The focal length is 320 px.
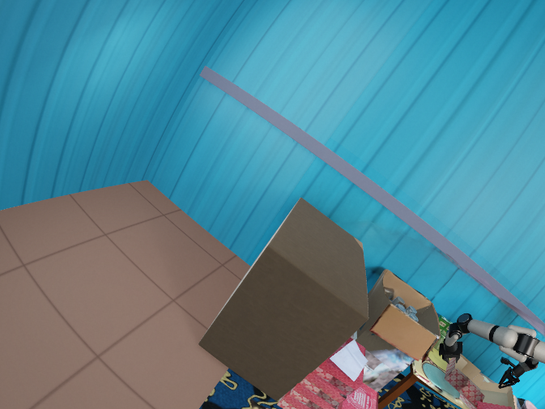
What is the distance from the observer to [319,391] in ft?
2.801

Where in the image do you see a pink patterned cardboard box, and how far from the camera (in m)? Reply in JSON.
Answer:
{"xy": [480, 401], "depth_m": 0.908}

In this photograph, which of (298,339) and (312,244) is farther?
(312,244)

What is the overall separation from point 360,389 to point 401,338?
0.797 ft

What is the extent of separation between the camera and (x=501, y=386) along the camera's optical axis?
3.235 feet

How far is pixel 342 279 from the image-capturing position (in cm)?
88.3

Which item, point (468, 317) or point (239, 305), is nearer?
point (239, 305)

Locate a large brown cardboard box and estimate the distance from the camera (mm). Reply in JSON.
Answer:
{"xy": [301, 296], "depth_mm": 812}

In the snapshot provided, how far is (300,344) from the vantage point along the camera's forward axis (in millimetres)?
842

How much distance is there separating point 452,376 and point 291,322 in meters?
0.771

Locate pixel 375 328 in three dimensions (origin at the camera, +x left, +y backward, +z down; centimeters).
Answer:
(-34.9, -99.2, 42.9)

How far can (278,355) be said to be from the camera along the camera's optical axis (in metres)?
0.877

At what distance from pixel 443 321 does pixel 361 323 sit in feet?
2.474

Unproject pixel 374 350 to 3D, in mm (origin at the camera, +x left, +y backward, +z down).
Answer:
(-369, -1044, 543)

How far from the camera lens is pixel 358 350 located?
93.5 centimetres

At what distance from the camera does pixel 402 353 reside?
3.294ft

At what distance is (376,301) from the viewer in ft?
3.559

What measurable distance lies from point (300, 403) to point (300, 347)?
238mm

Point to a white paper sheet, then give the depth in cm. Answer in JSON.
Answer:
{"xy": [357, 361], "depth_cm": 88.7}

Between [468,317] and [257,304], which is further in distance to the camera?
[468,317]
